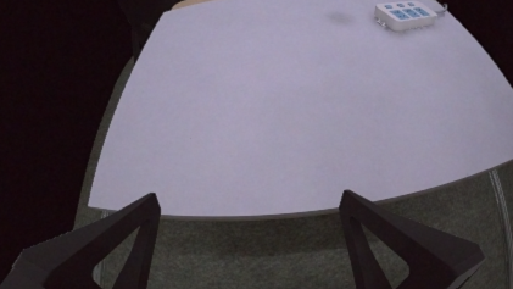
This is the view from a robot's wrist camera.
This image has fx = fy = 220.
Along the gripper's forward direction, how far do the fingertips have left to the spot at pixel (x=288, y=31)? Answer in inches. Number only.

12.5

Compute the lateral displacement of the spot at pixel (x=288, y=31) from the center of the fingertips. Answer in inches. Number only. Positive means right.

2.8

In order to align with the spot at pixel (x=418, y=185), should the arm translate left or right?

right

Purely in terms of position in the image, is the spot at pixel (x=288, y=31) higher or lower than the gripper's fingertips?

higher

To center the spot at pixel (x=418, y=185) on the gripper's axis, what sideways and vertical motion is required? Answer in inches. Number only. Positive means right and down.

7.4, 2.2

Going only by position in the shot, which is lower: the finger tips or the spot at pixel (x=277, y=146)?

the finger tips

